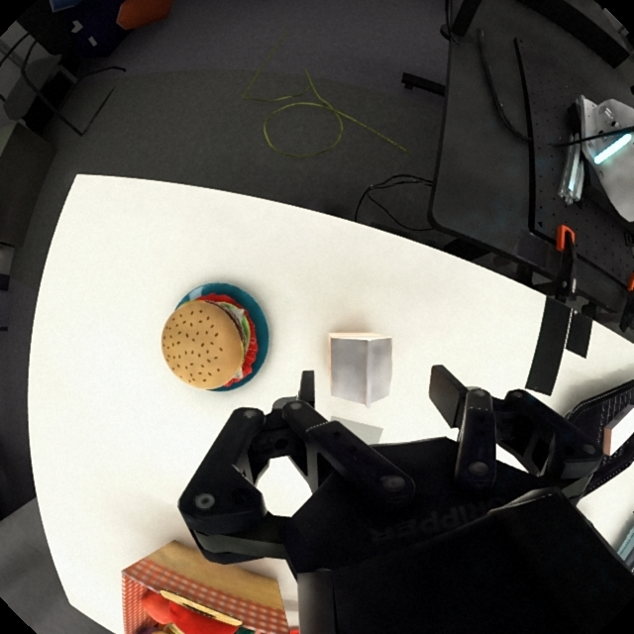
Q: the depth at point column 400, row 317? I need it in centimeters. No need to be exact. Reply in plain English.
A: Point column 400, row 317 has a depth from the camera of 26 cm.
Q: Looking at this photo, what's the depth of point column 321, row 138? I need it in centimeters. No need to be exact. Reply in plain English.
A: In camera coordinates, point column 321, row 138 has a depth of 105 cm.
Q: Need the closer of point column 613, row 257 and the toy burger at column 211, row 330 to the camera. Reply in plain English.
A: Of point column 613, row 257 and the toy burger at column 211, row 330, nearest the camera position is the toy burger at column 211, row 330.
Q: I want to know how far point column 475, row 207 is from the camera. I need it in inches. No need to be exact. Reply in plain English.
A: Along the camera's viewing axis, point column 475, row 207 is 12 in out.
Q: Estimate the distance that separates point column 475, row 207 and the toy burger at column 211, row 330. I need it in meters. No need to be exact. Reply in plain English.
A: As the crow flies, point column 475, row 207 to the toy burger at column 211, row 330 is 0.32 m.
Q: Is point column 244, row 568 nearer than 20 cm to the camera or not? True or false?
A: false
